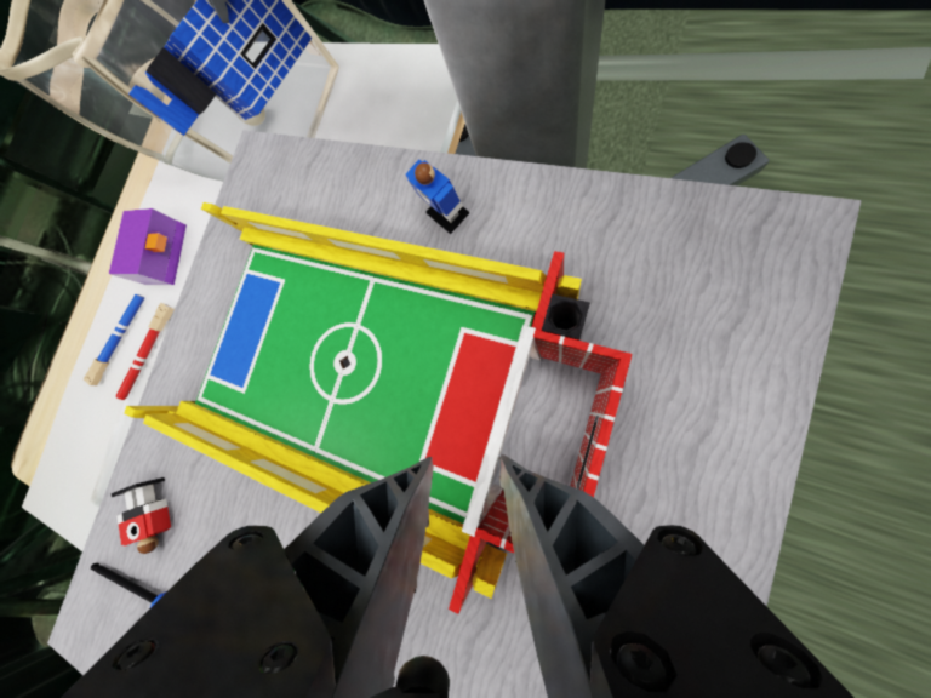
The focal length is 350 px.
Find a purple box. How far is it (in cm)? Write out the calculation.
Location: (141, 257)
Endpoints: (140, 283), (157, 211)
Apparent size = sqrt((157 - 140)^2 + (283 - 211)^2) = 74 px
Real size ≈ 10.8 cm
Distance = focal length * real size / apparent size = 350 * 10.8 / 74 = 51.1 cm
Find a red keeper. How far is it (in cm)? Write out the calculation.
Location: (141, 513)
Endpoints: (137, 483), (151, 552)
Apparent size = sqrt((151 - 137)^2 + (552 - 483)^2) = 70 px
Real size ≈ 5.2 cm
Distance = focal length * real size / apparent size = 350 * 5.2 / 70 = 26.0 cm
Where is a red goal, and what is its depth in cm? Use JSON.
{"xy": [555, 330], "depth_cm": 17.8}
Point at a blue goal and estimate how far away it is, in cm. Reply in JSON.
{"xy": [215, 52], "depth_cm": 28.5}
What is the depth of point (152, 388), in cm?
29.8
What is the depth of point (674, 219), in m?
0.210
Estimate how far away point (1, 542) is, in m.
1.175
